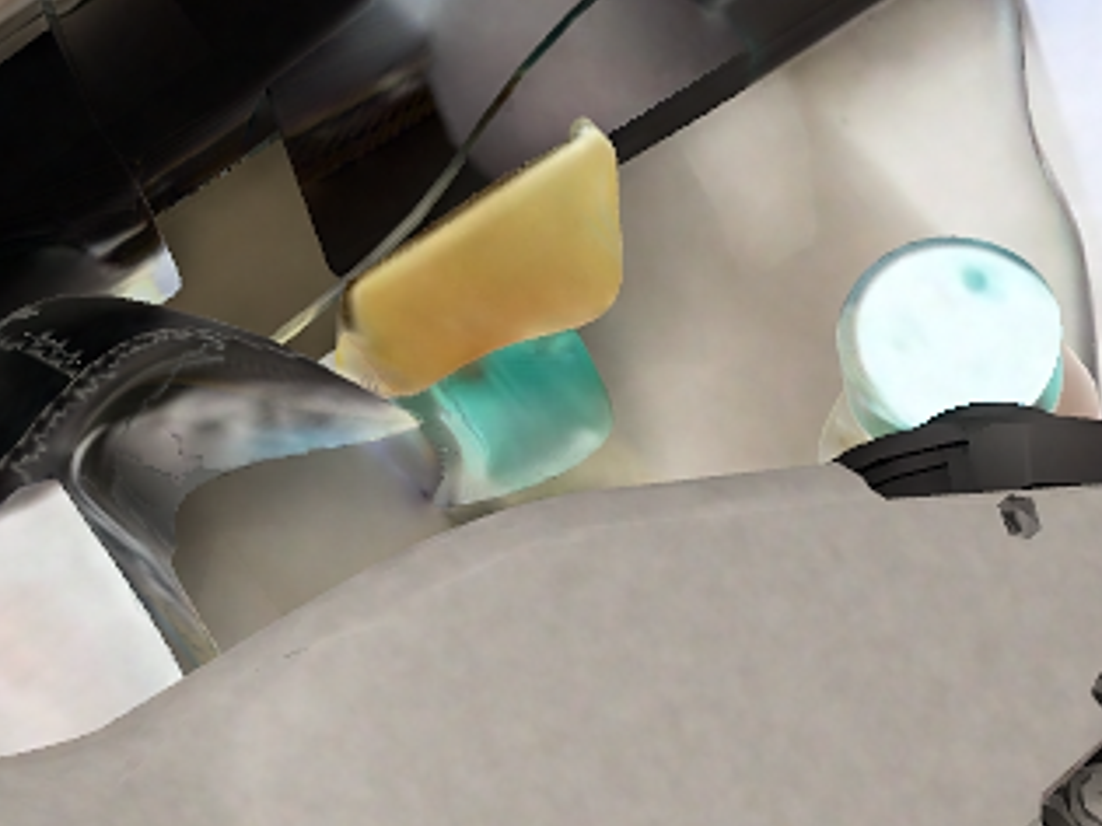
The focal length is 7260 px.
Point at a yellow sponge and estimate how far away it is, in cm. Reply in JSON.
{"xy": [561, 222], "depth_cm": 146.2}
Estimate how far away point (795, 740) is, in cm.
104.6
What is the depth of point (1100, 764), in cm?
108.6
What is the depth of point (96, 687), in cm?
138.3
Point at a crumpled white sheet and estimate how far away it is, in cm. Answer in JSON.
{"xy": [1093, 57], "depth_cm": 151.1}
